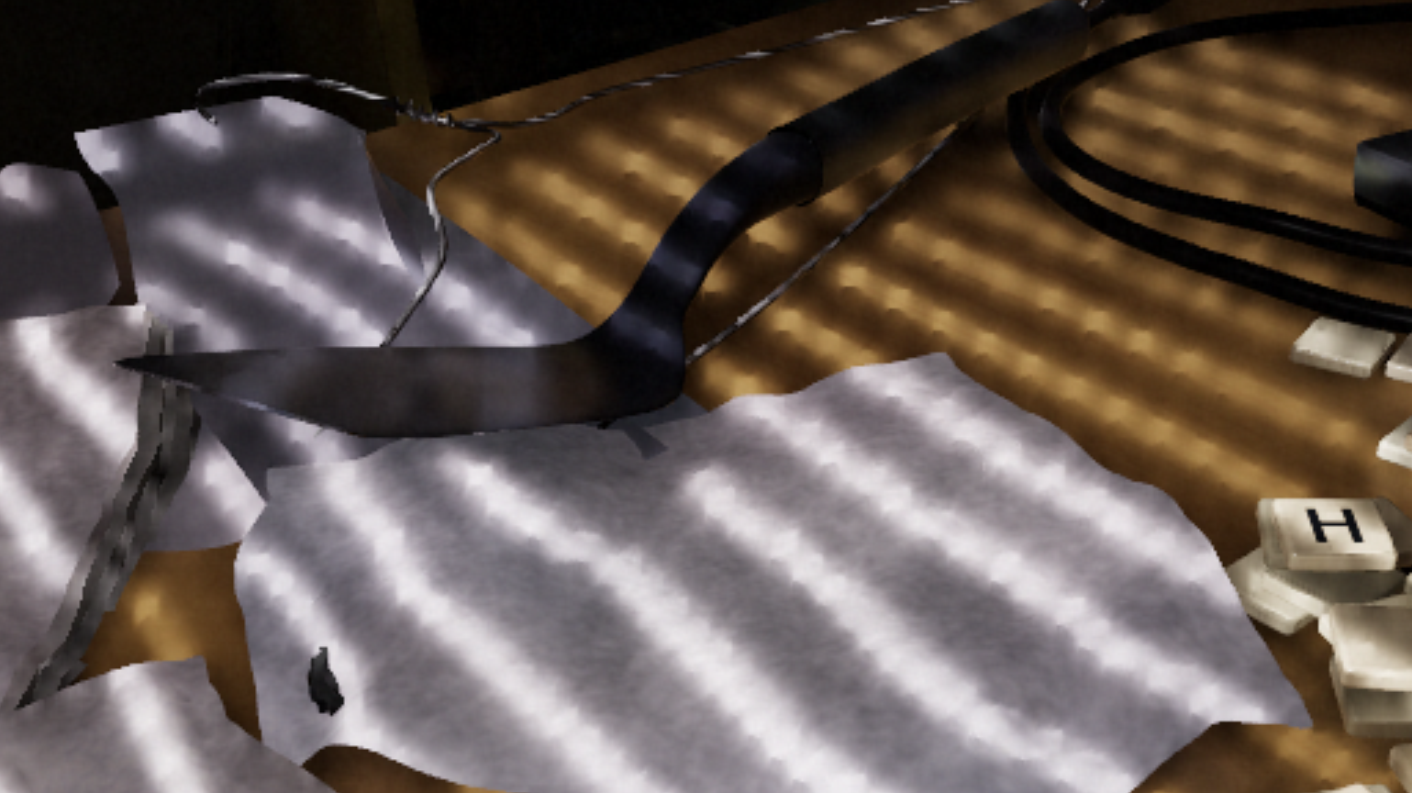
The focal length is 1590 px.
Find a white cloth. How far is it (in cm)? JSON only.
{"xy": [532, 582], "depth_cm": 30.4}
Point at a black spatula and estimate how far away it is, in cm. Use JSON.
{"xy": [389, 406], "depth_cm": 30.7}
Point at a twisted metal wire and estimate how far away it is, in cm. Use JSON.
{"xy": [477, 122], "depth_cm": 51.3}
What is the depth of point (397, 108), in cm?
51.9
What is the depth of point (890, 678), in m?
0.270
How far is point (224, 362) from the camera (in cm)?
33.5
